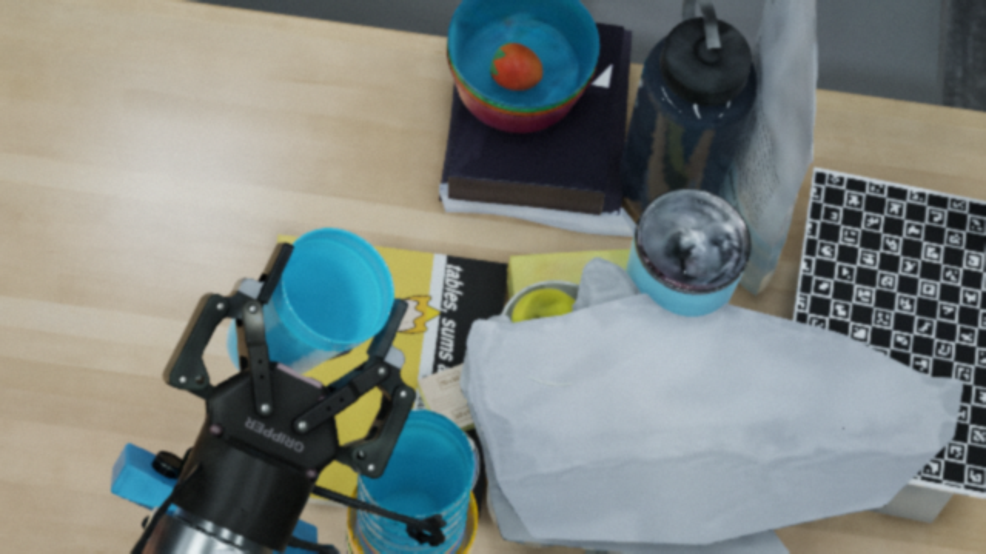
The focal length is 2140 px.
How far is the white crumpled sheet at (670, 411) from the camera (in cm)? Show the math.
Actual size ≈ 37.2 cm
Edge pixels: (460, 389), (948, 441)
Size in the image = √((948 - 460)² + (441 - 389)²) = 491 px
Distance = focal length × actual size / size in the image = 2140 × 37.2 / 491 = 162.1 cm
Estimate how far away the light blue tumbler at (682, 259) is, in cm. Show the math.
Actual size ≈ 9.5 cm
Edge pixels: (660, 305), (716, 194)
Size in the image = √((716 - 660)² + (305 - 194)²) = 124 px
Distance = focal length × actual size / size in the image = 2140 × 9.5 / 124 = 164.0 cm
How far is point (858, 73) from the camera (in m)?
3.120
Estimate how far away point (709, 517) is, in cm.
159.5
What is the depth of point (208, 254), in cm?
176.2
